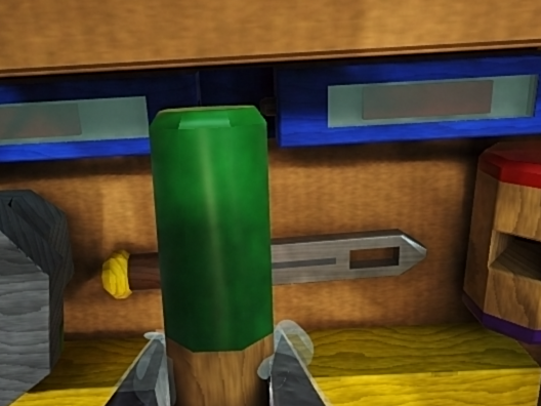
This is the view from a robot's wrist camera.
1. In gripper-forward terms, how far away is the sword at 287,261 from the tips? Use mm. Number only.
86
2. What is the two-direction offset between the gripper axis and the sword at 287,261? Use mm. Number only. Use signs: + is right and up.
(+24, -40)
